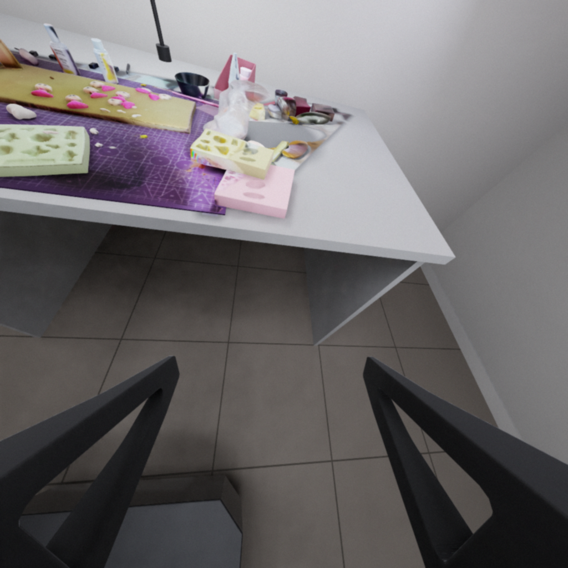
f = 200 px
the pale green silicone mold at column 62, row 150 z-depth (centimeters): 29.1
direct distance the light pink silicone mold at column 274, row 196–the olive board at column 18, row 79 (centimeters): 54.9
farther from camera (the black container at column 191, row 85 vs the yellow silicone block mold at column 235, row 150): black container
the olive board at column 18, row 79 or the surface at column 504, row 288 nearer camera: olive board at column 18, row 79
